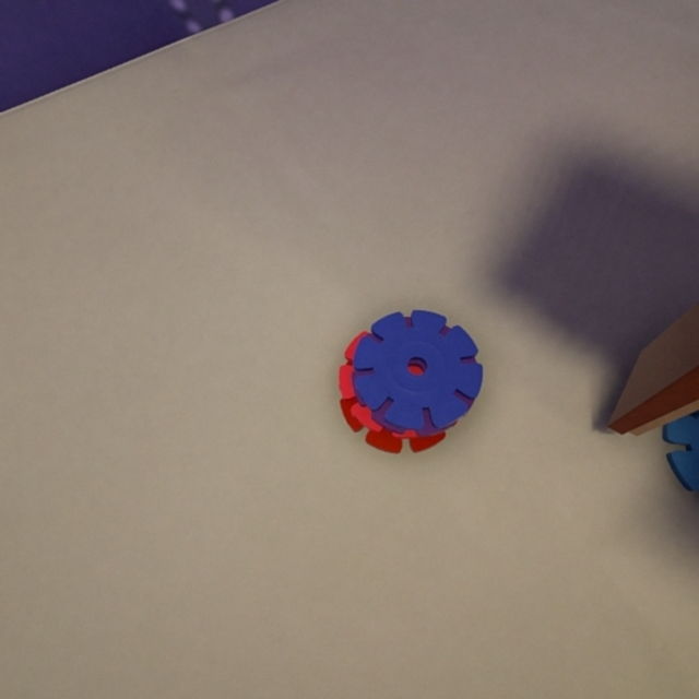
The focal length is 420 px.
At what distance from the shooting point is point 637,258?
0.13 meters

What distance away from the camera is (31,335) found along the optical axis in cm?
12.5

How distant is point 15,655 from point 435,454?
0.10 meters

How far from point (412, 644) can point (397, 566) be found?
1.5 cm

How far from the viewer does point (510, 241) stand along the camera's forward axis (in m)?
0.13

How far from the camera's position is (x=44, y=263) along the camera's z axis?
0.14 m

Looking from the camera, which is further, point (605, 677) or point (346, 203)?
point (346, 203)

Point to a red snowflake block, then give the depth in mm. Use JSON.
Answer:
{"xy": [383, 445], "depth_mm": 105}

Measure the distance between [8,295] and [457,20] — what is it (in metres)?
0.21

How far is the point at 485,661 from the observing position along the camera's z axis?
0.09m

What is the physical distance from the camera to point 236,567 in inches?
3.82

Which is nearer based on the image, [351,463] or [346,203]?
[351,463]

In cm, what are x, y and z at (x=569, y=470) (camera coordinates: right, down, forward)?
(5.4, 3.0, 10.4)

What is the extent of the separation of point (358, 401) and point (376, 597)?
4.4 cm

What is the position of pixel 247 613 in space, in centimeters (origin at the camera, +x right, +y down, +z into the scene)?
(-2.3, 5.8, 9.3)

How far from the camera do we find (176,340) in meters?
0.12

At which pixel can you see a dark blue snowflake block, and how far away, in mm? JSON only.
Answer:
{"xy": [441, 379], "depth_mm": 105}

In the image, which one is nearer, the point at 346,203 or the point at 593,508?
the point at 593,508

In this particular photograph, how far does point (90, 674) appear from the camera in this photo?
8.9cm
